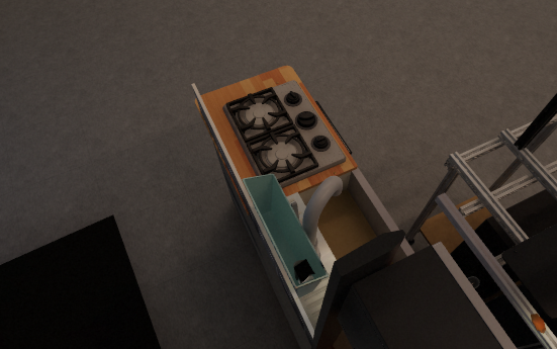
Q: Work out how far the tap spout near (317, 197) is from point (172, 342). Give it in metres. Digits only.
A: 0.88
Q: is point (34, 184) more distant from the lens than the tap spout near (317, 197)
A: yep
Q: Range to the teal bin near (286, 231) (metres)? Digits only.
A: 0.74
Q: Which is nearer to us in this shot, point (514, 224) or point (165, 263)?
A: point (514, 224)
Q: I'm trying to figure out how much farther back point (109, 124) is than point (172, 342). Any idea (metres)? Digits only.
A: 0.48
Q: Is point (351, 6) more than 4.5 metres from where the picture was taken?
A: nope
